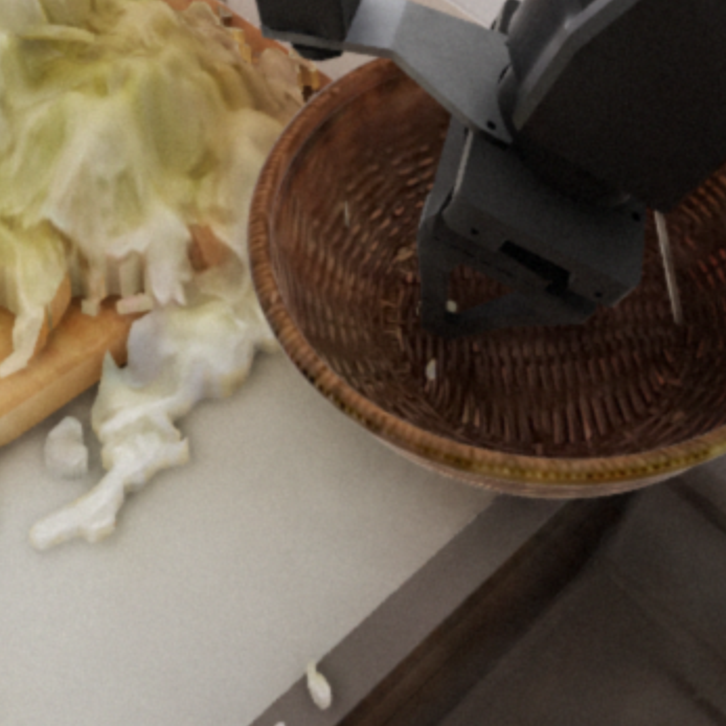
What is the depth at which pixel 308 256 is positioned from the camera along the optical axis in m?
0.349

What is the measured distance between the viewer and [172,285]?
1.172 ft

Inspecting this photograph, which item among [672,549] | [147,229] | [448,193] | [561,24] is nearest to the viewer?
[561,24]

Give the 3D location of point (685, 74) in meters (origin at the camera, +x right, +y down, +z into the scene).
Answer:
(0.081, -0.072, 0.190)

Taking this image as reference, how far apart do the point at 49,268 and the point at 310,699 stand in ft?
0.650

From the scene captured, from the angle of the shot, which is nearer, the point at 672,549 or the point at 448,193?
the point at 448,193

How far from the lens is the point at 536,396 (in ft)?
1.076

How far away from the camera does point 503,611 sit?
36.3cm

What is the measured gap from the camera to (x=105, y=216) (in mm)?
351

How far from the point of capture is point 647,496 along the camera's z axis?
398 mm

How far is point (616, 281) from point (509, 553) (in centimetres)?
11.9

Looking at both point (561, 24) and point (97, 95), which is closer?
point (561, 24)

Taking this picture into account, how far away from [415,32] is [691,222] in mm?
181

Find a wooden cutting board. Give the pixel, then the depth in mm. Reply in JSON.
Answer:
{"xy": [59, 377], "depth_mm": 342}

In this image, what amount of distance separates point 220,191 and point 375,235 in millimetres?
67

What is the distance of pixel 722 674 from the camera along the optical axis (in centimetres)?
43.6

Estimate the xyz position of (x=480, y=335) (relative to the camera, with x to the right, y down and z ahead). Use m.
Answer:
(0.054, -0.011, 0.347)

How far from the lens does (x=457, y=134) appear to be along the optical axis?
10.72 inches
